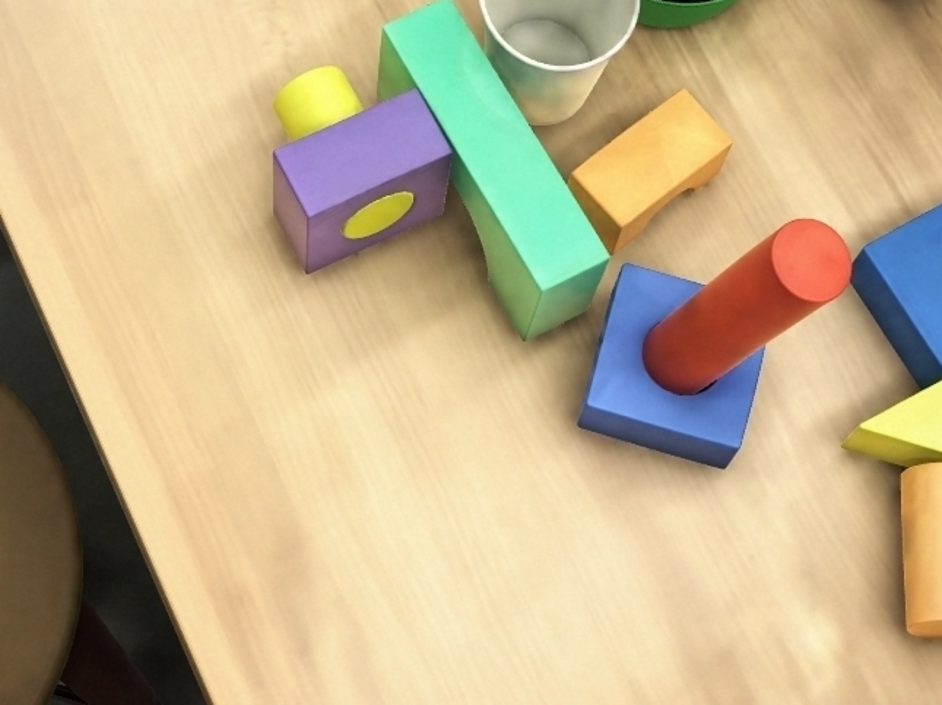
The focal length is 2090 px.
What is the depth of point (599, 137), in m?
1.063
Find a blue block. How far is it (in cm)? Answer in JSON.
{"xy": [618, 368], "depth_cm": 98.2}
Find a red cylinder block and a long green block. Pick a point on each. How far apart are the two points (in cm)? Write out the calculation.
Red cylinder block: at (755, 308), depth ≈ 88.6 cm
Long green block: at (532, 222), depth ≈ 96.0 cm
Offset in the image plane ≈ 10.3 cm
Depth offset = 96.0 − 88.6 = 7.4 cm
Straight-line distance = √(offset in the image plane² + depth offset²) = √(10.3² + 7.4²) = 12.7 cm
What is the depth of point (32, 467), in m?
1.276
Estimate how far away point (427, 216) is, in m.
1.030
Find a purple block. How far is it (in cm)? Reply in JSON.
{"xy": [409, 158], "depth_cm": 96.4}
